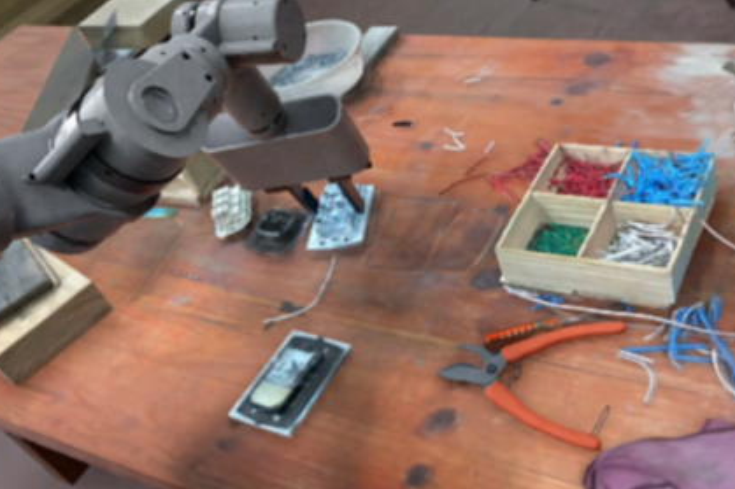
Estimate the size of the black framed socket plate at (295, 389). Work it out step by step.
Real size ≈ 12.3 cm
Opposite edges: (258, 427), (323, 336)
Size in the image = √((323 - 258)² + (427 - 336)²) = 112 px
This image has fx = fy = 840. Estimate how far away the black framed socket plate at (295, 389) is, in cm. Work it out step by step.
Depth = focal length · real size / size in the image = 840 · 12.3 / 112 = 92.2 cm
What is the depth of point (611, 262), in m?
0.82
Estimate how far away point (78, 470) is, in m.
1.94
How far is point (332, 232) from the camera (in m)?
1.02
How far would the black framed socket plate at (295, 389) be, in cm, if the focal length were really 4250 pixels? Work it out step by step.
Depth = focal length · real size / size in the image = 4250 · 12.3 / 112 = 466.7 cm
